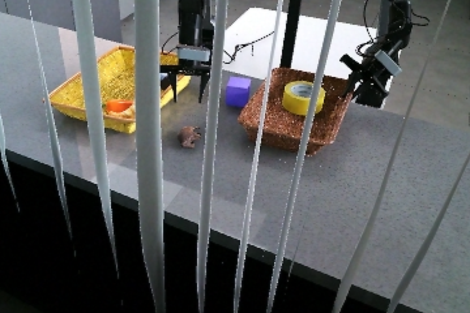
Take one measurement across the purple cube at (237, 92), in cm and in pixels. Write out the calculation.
True size: about 8.1 cm
Edge pixels: (236, 105), (239, 77)
Apparent size = sqrt((239 - 236)^2 + (105 - 77)^2) = 28 px
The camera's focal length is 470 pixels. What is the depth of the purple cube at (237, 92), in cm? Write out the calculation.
Distance from the camera = focal length * true size / apparent size = 470 * 8.1 / 28 = 136.0 cm
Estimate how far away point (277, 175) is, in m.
1.08
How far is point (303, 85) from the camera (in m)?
1.30
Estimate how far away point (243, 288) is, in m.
1.08
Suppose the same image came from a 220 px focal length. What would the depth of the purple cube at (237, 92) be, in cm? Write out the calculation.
Distance from the camera = focal length * true size / apparent size = 220 * 8.1 / 28 = 63.6 cm
